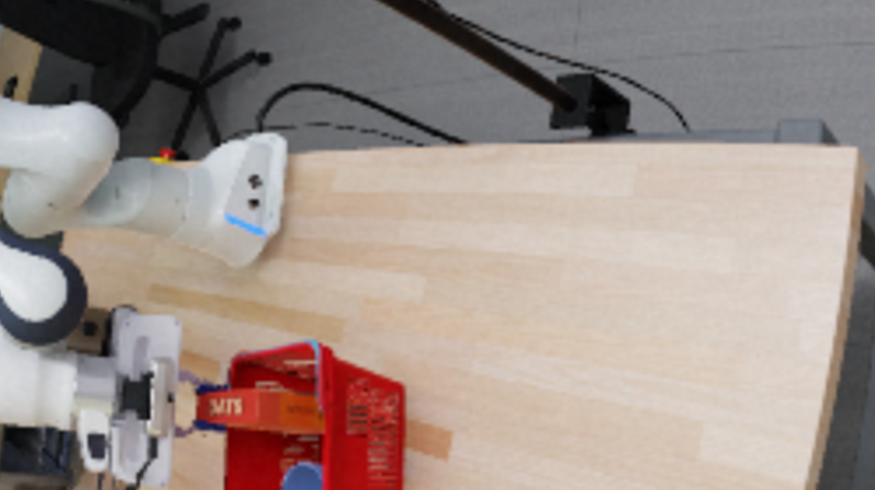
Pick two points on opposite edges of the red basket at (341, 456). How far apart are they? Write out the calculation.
Physical span: about 22.7 cm
Opposite edges: (224, 472), (401, 472)
Span in the image = 401 - 224 = 177 px
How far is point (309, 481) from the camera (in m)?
0.984
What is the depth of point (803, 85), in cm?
141.4
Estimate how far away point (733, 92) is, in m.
1.527
